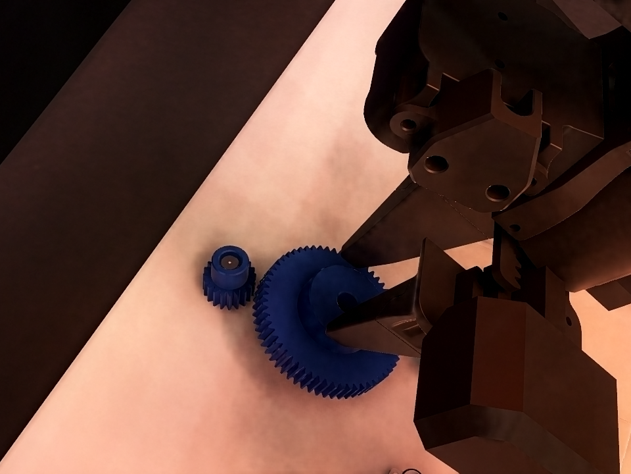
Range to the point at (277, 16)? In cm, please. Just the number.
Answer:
53
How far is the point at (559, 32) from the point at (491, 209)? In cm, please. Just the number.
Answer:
6
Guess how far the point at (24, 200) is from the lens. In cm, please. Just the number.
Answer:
44
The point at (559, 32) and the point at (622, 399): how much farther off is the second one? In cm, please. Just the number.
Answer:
12
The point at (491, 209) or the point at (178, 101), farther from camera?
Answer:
point at (178, 101)
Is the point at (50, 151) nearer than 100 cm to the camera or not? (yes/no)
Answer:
Yes.
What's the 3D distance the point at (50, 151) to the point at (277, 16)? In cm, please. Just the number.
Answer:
15
